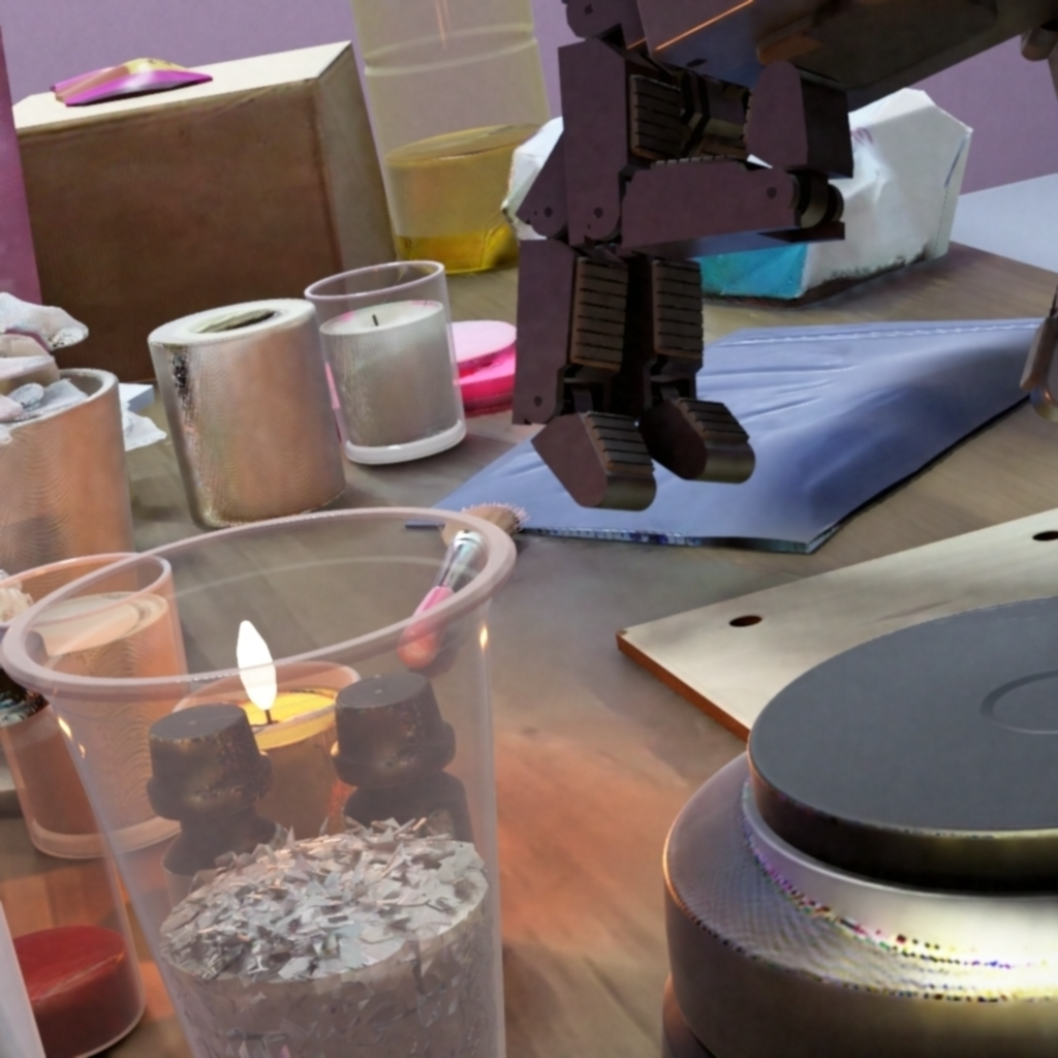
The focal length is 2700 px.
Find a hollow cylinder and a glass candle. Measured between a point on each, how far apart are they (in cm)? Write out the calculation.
Hollow cylinder: pixel (256, 445), depth ≈ 93.0 cm
Glass candle: pixel (405, 311), depth ≈ 97.0 cm
Difference across the image ≈ 7.0 cm
Depth difference = 97.0 - 93.0 = 4.0 cm
Straight-line distance = sqrt(difference across the image^2 + depth difference^2) = sqrt(7.0^2 + 4.0^2) = 8.1 cm
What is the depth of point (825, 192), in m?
0.669
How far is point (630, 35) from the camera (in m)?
0.688
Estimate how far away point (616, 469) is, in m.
0.728
